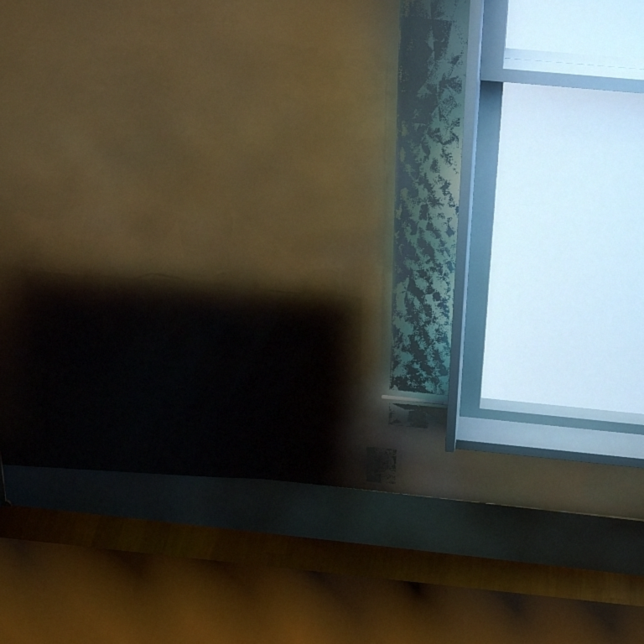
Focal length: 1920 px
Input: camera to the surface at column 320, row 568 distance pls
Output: 444 cm
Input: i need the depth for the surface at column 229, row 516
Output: 450 cm
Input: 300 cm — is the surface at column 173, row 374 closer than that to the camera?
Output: no
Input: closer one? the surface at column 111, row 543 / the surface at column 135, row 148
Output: the surface at column 135, row 148
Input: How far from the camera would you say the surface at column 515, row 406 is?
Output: 409 cm
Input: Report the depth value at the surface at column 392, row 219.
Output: 386 cm
